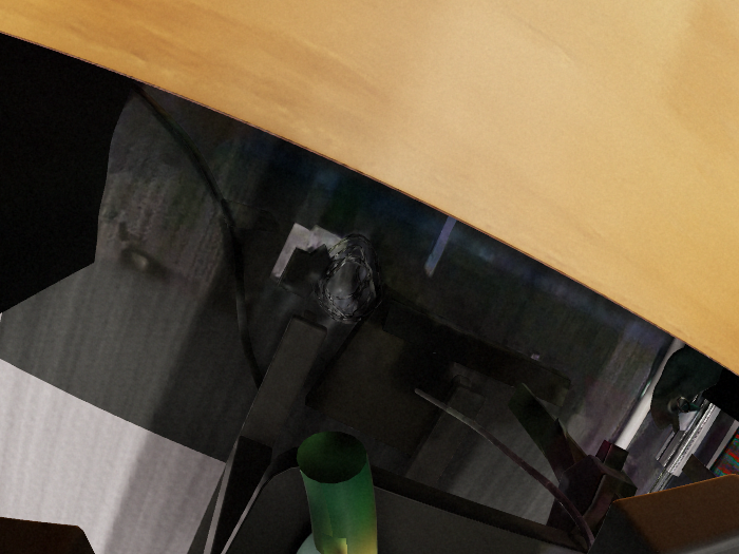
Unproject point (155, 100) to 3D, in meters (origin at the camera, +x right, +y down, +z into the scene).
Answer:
(-0.400, -0.338, 0.937)

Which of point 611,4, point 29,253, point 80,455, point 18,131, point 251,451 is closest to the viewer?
point 611,4

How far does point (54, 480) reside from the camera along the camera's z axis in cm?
108.4

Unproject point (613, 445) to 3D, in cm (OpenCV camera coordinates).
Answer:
(14.6, 9.8, 28.8)

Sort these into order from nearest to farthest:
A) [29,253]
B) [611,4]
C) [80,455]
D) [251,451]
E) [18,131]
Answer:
[611,4], [18,131], [29,253], [251,451], [80,455]

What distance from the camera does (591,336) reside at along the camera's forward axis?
1.129 m

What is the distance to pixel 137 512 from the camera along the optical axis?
1.120 metres

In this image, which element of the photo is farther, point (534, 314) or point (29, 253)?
point (534, 314)

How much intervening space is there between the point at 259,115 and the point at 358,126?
29 mm

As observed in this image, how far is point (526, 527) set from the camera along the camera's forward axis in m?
0.224

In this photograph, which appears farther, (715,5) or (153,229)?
(153,229)

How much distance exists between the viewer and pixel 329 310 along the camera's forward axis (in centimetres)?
105.8

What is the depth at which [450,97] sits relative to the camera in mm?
157

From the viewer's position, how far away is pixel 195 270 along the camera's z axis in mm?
1015

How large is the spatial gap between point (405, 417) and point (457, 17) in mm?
999

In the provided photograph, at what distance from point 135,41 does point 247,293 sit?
913 mm

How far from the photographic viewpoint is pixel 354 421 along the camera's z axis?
1.072 meters

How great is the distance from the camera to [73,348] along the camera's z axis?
102.2 cm

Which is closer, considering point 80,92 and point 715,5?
point 715,5

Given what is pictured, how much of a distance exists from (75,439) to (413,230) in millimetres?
877

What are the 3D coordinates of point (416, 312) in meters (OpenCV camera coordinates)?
(0.085, 0.064, 0.972)

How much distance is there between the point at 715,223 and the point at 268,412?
0.913 meters

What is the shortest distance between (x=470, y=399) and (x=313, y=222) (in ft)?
1.491
